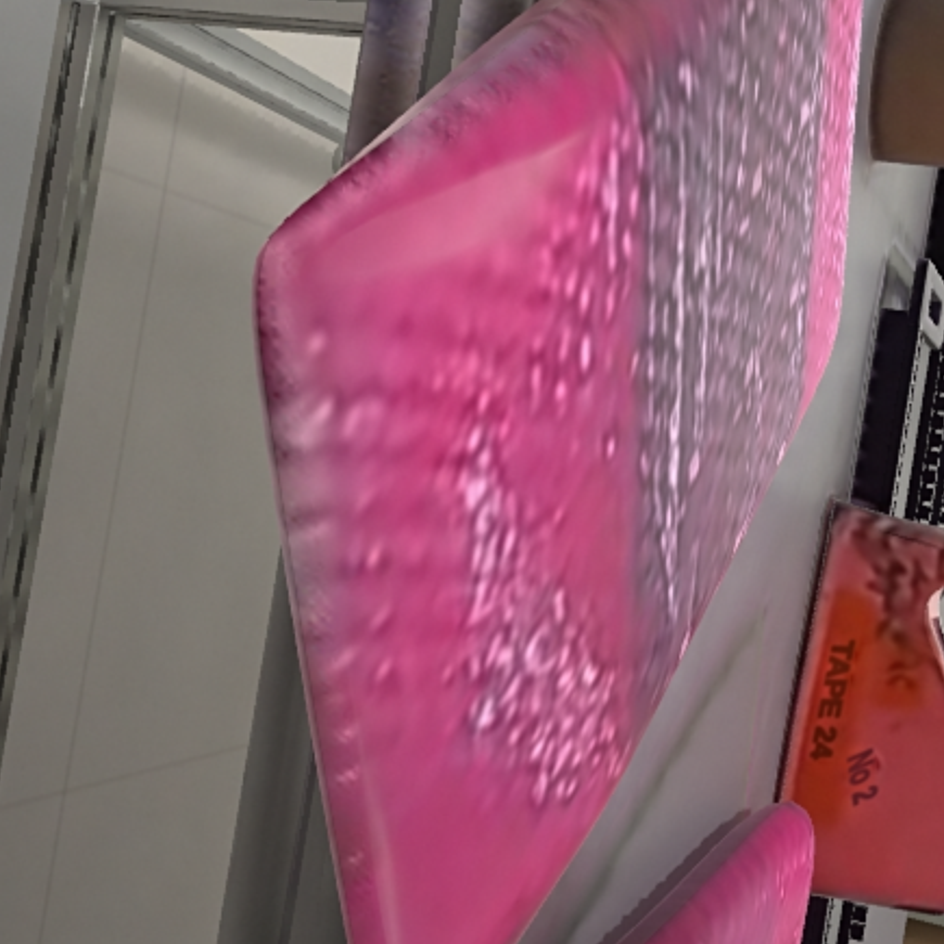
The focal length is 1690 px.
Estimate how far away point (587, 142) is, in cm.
31.0
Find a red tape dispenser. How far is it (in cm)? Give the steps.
Pixel: (877, 730)
Endpoints: (859, 902), (924, 523)
Apparent size = sqrt((924 - 859)^2 + (902 - 523)^2) = 385 px
Actual size ≈ 18.8 cm
Distance = focal length * actual size / apparent size = 1690 * 18.8 / 385 = 82.5 cm
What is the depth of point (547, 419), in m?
0.318
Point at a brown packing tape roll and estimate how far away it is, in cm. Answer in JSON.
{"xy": [940, 55], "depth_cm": 78.0}
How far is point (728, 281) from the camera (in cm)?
41.1
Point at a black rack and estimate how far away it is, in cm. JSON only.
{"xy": [884, 435], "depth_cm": 92.6}
